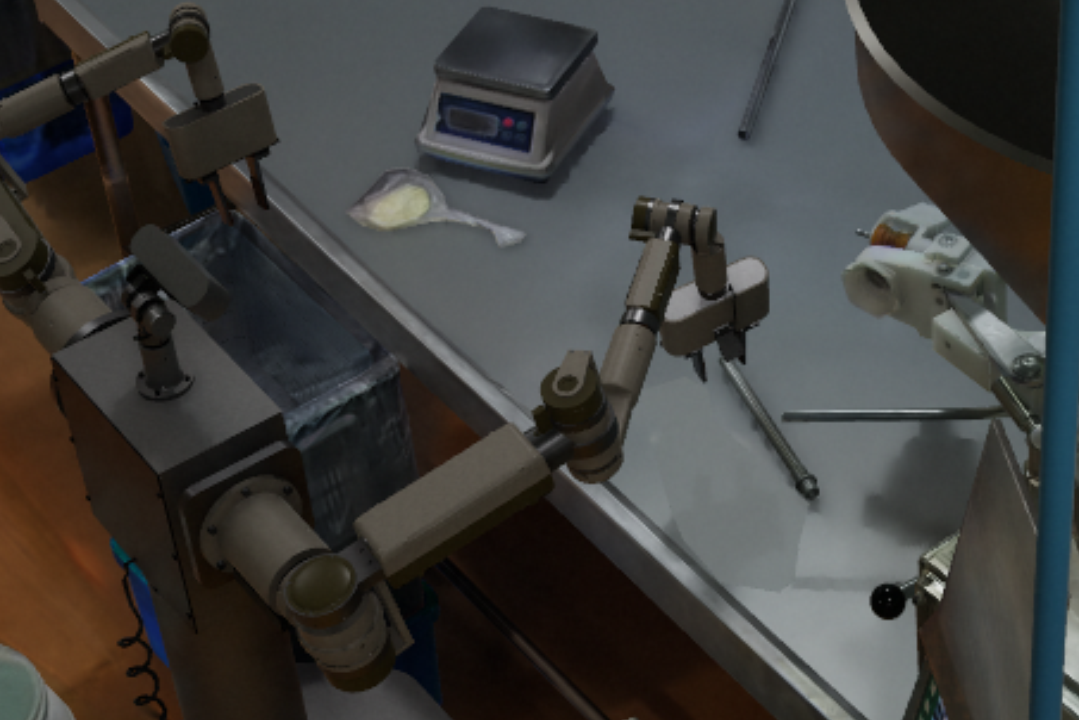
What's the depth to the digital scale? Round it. 4.1 m.
